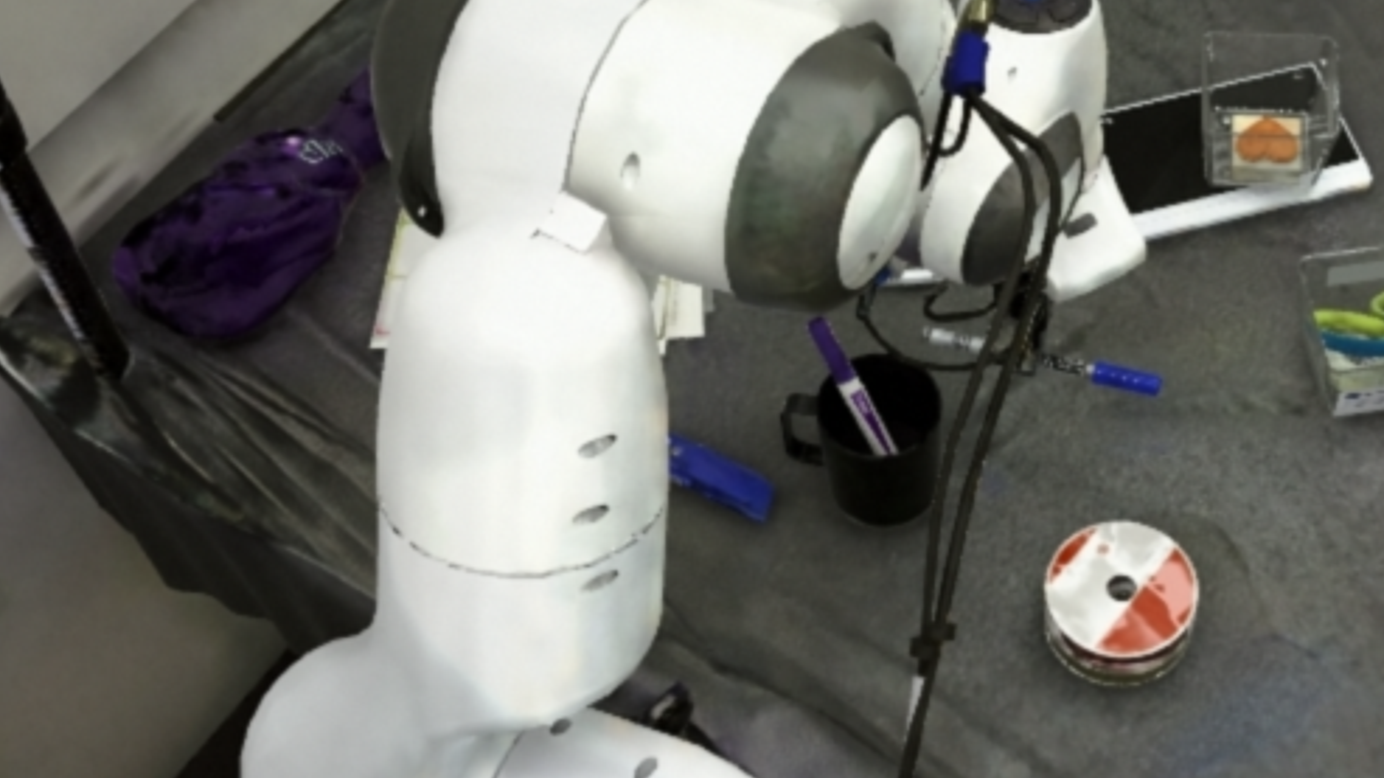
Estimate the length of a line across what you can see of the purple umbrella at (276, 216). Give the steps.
Physical size ~ 10.6 cm
Opposite edges: (228, 154), (317, 270)
Size in the image = sqrt((317 - 228)**2 + (270 - 154)**2) = 146 px
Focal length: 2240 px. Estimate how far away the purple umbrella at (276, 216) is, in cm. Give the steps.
Depth = focal length * physical size / size in the image = 2240 * 10.6 / 146 = 162.6 cm
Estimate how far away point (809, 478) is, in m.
1.558
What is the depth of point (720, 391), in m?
1.597
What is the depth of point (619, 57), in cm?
81.0
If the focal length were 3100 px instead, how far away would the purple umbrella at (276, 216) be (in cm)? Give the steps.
Depth = focal length * physical size / size in the image = 3100 * 10.6 / 146 = 225.1 cm
